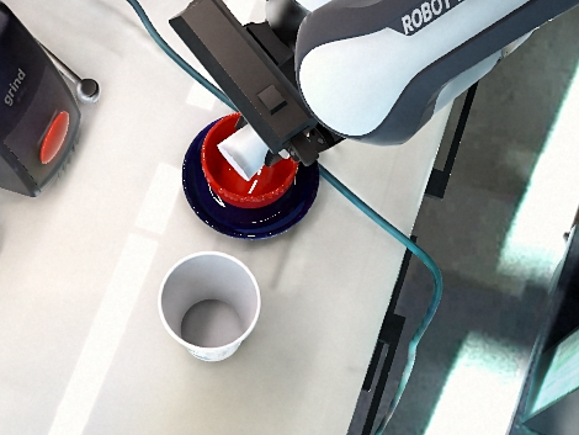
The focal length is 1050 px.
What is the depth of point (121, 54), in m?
1.13
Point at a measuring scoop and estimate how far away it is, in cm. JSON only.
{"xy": [88, 86], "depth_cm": 109.7}
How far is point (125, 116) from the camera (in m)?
1.10
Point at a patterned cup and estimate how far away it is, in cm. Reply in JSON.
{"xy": [211, 309], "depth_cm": 100.8}
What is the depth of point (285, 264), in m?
1.03
